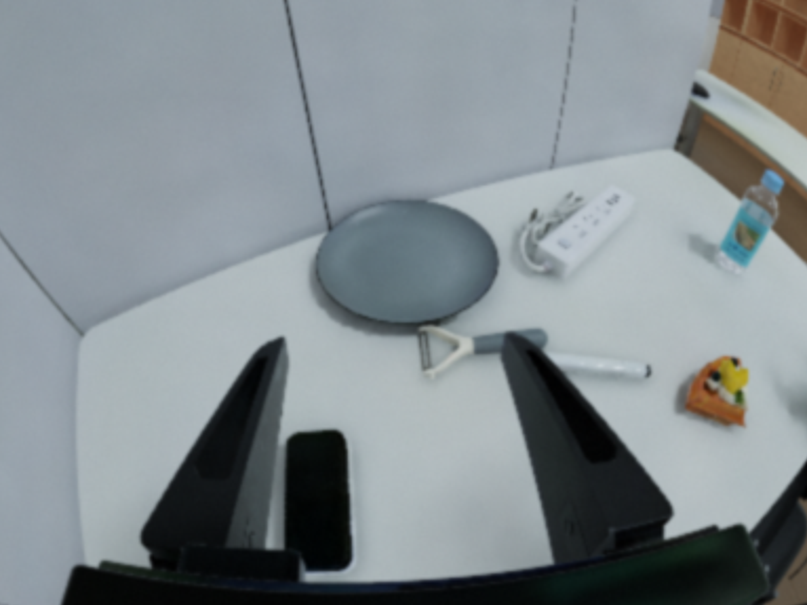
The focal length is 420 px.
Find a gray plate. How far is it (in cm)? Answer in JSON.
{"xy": [371, 243], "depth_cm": 54.7}
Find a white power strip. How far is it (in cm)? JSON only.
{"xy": [557, 247], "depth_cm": 47.5}
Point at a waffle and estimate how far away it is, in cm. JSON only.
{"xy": [727, 401], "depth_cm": 32.6}
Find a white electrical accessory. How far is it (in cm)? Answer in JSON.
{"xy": [527, 228], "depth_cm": 51.1}
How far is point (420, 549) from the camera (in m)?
0.335
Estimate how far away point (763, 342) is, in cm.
39.3
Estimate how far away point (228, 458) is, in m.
0.096
